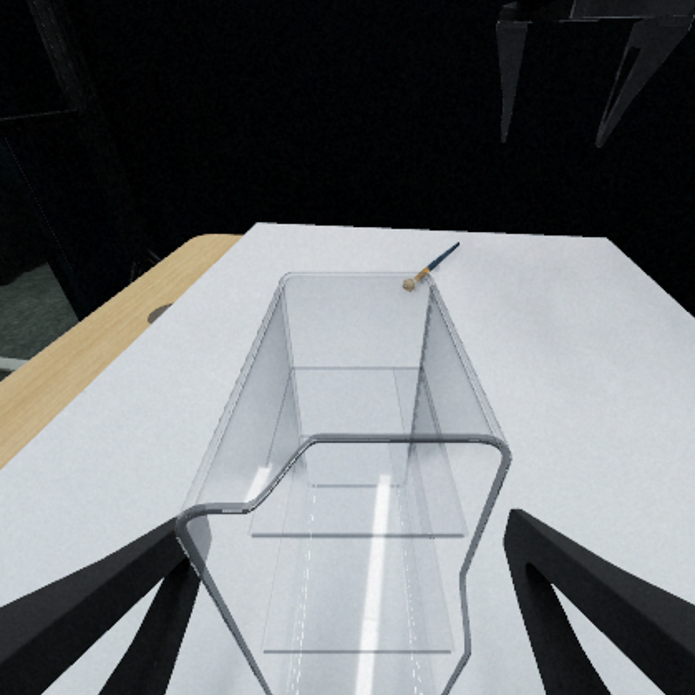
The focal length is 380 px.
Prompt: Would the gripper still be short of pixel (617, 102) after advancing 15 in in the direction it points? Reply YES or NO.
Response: NO

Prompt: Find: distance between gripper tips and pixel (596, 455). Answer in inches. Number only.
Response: 7.4

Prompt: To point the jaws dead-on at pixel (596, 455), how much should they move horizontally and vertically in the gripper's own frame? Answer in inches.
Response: right 5.7, then down 1.9

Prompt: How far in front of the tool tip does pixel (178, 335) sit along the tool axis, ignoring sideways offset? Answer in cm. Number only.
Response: 23.7

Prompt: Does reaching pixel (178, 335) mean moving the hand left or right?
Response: left

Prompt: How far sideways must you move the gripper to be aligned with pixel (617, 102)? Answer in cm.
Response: right 19.2

